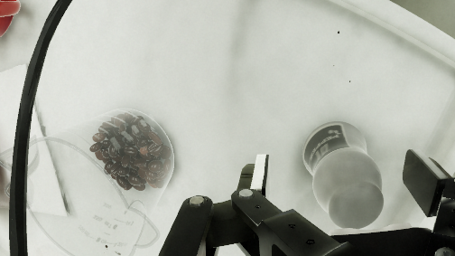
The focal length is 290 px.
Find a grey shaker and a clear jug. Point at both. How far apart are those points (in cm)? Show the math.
Grey shaker: pixel (336, 192), depth ≈ 13.0 cm
Clear jug: pixel (118, 156), depth ≈ 13.2 cm
Gap in the image plane ≈ 10.7 cm
Depth gap = 13.2 - 13.0 = 0.2 cm
Straight-line distance = √(gap in the image plane² + depth gap²) = √(10.7² + 0.2²) = 10.7 cm
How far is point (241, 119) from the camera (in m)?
0.194
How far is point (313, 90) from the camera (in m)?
0.187
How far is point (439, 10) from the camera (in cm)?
84.2
